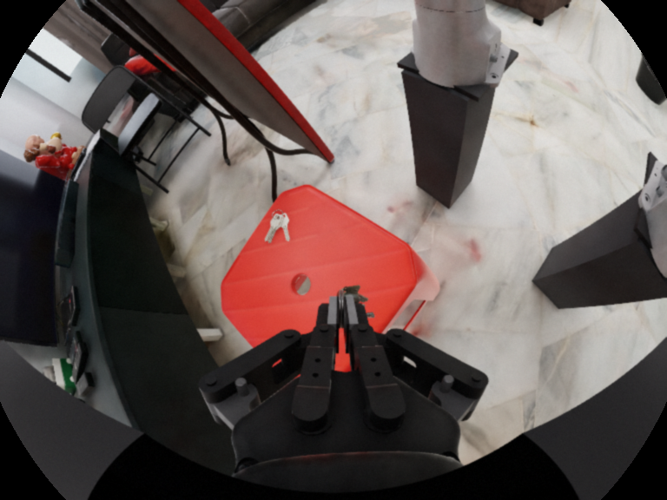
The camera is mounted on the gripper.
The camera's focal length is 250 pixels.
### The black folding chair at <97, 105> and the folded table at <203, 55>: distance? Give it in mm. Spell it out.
One thousand three hundred seventy-four millimetres

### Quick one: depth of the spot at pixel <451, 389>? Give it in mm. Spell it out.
Ninety-two millimetres

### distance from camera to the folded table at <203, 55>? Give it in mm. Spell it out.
Three hundred seventy-two millimetres

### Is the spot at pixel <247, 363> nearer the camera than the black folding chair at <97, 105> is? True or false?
True

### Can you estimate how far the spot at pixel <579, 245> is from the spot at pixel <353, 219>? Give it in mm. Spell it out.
Five hundred sixty-one millimetres

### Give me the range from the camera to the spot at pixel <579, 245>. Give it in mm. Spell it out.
Three hundred ninety-nine millimetres

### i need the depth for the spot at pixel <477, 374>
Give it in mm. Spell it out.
Eighty-seven millimetres

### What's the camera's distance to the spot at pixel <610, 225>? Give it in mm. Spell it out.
Two hundred eighty-five millimetres

